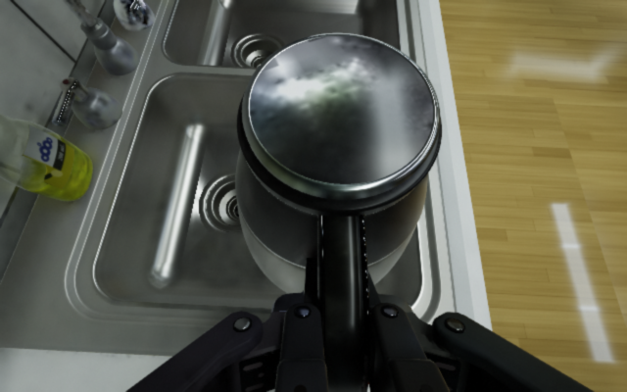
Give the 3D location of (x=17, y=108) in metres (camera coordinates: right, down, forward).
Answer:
(-0.399, -0.118, 0.353)

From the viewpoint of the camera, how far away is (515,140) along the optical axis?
1.399 meters

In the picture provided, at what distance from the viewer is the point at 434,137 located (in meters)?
0.096

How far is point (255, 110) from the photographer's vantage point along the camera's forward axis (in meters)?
0.100

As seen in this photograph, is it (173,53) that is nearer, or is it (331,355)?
(331,355)

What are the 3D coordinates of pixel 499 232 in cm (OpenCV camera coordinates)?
(86.9, 17.2, 122.7)

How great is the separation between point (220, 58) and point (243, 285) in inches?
20.03

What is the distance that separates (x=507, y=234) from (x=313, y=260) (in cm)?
143.3

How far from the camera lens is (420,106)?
10.1 centimetres

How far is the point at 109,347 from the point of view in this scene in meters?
0.294

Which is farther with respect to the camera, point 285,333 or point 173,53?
point 173,53

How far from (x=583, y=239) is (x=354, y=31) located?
4.696 feet

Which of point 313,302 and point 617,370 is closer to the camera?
point 313,302

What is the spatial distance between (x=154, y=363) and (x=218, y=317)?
80 mm

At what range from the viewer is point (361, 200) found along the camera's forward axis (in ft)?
0.312

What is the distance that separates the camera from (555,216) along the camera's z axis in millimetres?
1260

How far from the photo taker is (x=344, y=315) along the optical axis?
8.9cm
